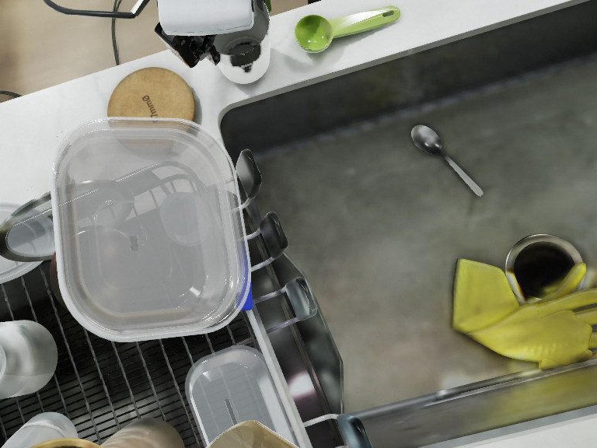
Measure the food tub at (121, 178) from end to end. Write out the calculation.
Physical span ≈ 17.4 cm
Edges: (137, 117), (161, 338)
Span in the image = sqrt((161 - 137)^2 + (338 - 117)^2) = 222 px
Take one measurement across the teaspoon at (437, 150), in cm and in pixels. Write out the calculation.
Physical span ≈ 13.3 cm
Edges: (413, 126), (481, 195)
Span in the image = sqrt((481 - 413)^2 + (195 - 126)^2) = 97 px
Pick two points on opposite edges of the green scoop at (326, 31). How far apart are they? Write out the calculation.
Physical span ≈ 9.9 cm
Edges: (293, 35), (384, 25)
Span in the image = sqrt((384 - 293)^2 + (35 - 25)^2) = 92 px
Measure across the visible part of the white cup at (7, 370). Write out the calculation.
Physical span ≈ 6.7 cm
Edges: (2, 322), (11, 397)
Span in the image = sqrt((11 - 2)^2 + (397 - 322)^2) = 76 px
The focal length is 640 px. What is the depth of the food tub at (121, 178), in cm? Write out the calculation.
Depth = focal length * physical span / span in the image = 640 * 17.4 / 222 = 50.2 cm
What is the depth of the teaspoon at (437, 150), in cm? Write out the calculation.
Depth = focal length * physical span / span in the image = 640 * 13.3 / 97 = 87.8 cm
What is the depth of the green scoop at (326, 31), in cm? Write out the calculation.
Depth = focal length * physical span / span in the image = 640 * 9.9 / 92 = 68.9 cm
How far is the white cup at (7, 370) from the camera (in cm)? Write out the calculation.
Depth = focal length * physical span / span in the image = 640 * 6.7 / 76 = 56.4 cm
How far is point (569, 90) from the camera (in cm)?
88.3
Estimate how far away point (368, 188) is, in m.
0.91
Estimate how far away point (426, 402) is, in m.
0.85
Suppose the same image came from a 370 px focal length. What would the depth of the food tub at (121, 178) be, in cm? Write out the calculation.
Depth = focal length * physical span / span in the image = 370 * 17.4 / 222 = 29.0 cm
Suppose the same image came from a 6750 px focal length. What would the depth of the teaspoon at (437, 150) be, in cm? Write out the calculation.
Depth = focal length * physical span / span in the image = 6750 * 13.3 / 97 = 925.5 cm
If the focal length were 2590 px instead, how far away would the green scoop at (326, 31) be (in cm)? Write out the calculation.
Depth = focal length * physical span / span in the image = 2590 * 9.9 / 92 = 278.7 cm
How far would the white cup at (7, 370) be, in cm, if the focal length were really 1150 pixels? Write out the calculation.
Depth = focal length * physical span / span in the image = 1150 * 6.7 / 76 = 101.4 cm
